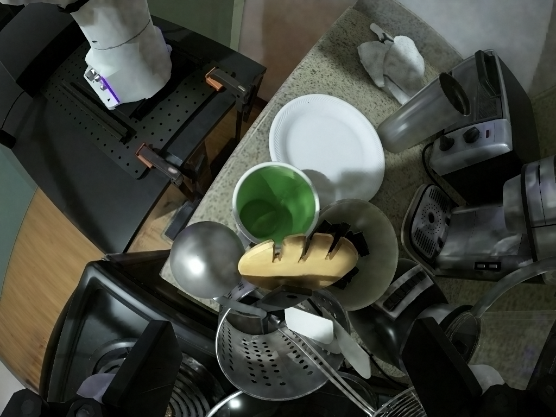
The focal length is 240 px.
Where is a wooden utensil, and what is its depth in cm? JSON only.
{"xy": [327, 271], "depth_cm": 12.9}
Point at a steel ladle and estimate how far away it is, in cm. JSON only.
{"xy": [203, 250], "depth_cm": 14.6}
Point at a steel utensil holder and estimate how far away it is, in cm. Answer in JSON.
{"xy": [296, 373], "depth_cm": 21.5}
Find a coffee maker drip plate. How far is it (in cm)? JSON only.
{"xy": [437, 212], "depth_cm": 42.5}
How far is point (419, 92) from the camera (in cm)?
31.8
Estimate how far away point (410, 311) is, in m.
0.297
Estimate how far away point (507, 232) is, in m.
0.278
